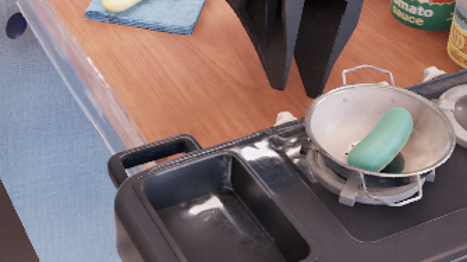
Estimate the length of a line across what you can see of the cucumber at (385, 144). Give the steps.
True size: about 2.2 cm
Edges: (370, 131), (396, 154)
Size in the image = sqrt((396 - 370)^2 + (154 - 131)^2) = 35 px
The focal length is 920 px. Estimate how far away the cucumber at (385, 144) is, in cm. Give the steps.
Depth = focal length * true size / size in the image = 920 * 2.2 / 35 = 57.8 cm
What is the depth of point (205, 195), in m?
0.652
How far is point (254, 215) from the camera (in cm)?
63.3
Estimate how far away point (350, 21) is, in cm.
72.0
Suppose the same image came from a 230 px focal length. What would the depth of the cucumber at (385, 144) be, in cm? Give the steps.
Depth = focal length * true size / size in the image = 230 * 2.2 / 35 = 14.5 cm
